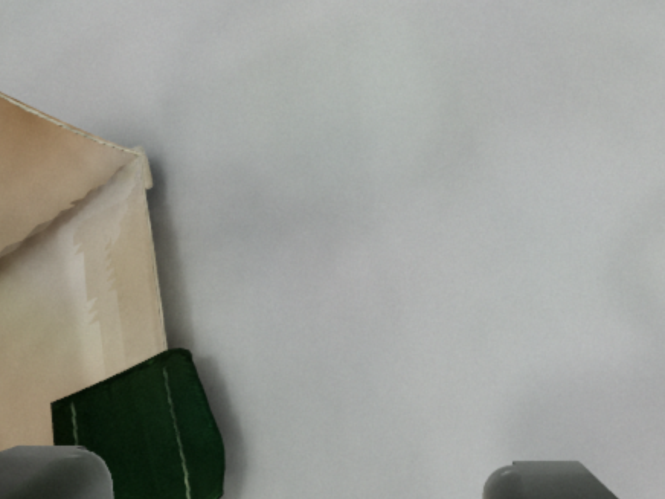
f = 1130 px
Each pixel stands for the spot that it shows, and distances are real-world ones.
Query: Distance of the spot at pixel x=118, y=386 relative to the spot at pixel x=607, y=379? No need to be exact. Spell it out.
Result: Five inches.
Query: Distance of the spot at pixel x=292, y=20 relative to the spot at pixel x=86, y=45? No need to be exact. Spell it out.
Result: Three inches.
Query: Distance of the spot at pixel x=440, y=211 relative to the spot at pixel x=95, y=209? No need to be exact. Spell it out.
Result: Four inches.
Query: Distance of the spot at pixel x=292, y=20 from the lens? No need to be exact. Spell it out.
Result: Thirteen inches.
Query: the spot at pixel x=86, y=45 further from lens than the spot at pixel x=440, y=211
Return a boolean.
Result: True
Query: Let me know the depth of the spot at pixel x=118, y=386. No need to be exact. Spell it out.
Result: Twelve inches.
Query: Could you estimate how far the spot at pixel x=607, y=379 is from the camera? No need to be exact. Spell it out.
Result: Eleven inches.
